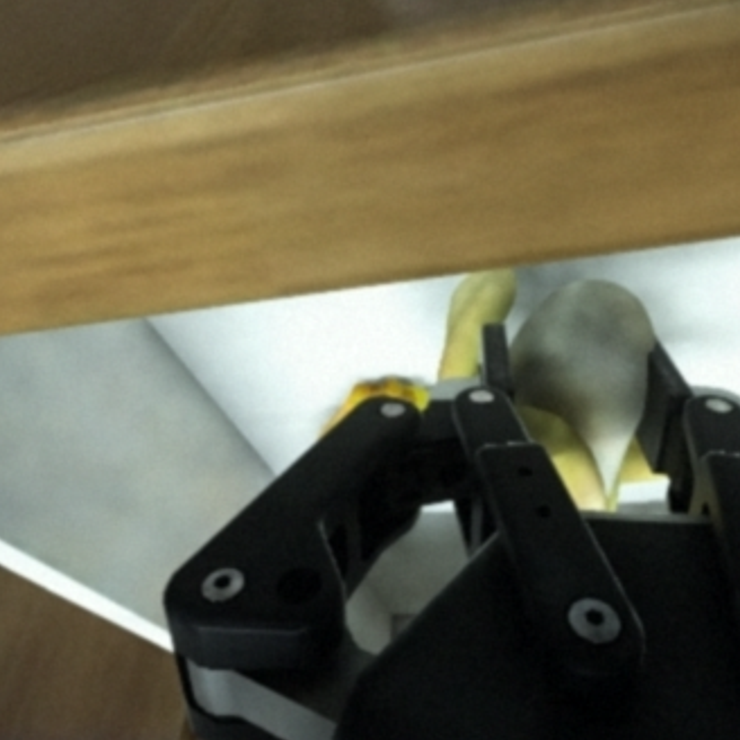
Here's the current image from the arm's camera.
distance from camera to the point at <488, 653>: 7.8cm
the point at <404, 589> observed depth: 48.6cm
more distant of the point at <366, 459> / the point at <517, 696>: The point at <366, 459>
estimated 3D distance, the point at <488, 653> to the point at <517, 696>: 0.6cm
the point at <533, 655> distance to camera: 7.7cm
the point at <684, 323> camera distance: 22.2cm
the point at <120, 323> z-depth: 23.3cm
